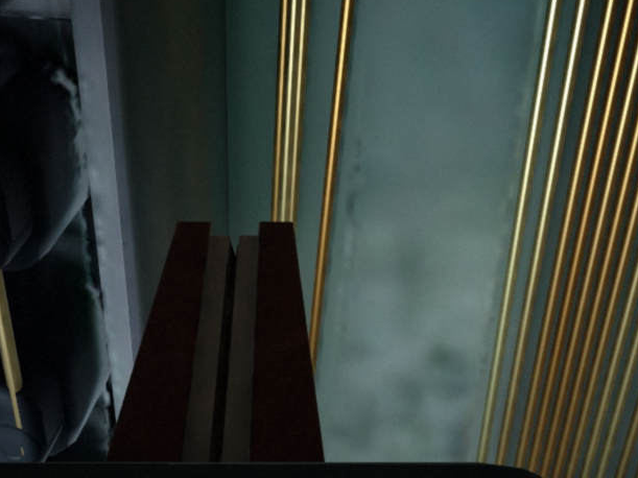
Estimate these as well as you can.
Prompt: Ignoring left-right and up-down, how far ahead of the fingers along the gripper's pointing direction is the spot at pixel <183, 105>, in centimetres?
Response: Approx. 6.3 cm.

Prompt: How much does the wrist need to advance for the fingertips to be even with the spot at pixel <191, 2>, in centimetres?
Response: The spot at pixel <191, 2>: 7.0 cm.

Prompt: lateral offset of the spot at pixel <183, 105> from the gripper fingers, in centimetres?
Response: Best guess: 1.2 cm left.

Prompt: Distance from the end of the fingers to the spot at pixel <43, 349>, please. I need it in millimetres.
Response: I estimate 69 mm.

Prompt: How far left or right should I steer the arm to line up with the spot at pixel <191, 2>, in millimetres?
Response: Approximately 10 mm left.

